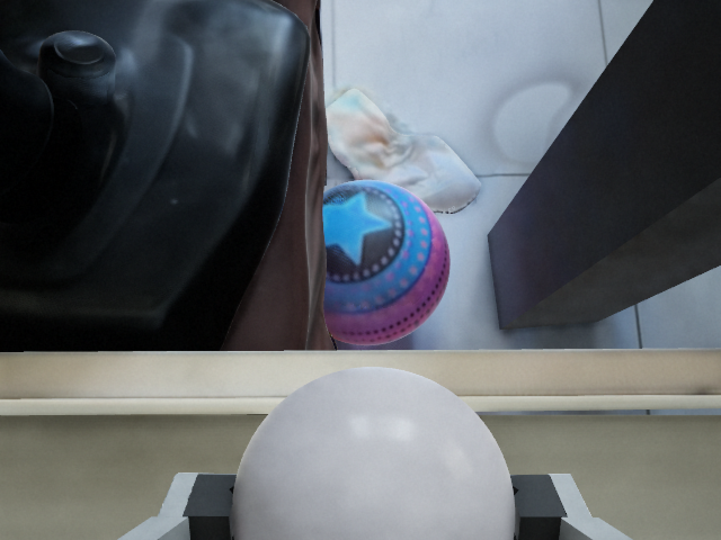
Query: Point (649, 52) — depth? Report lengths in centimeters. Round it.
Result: 49 centimeters.
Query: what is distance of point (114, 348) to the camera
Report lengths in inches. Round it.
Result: 18 inches.
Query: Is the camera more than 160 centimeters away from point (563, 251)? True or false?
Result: False.
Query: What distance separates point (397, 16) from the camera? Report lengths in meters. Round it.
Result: 1.10 meters.
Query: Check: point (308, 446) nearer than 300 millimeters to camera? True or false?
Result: True.
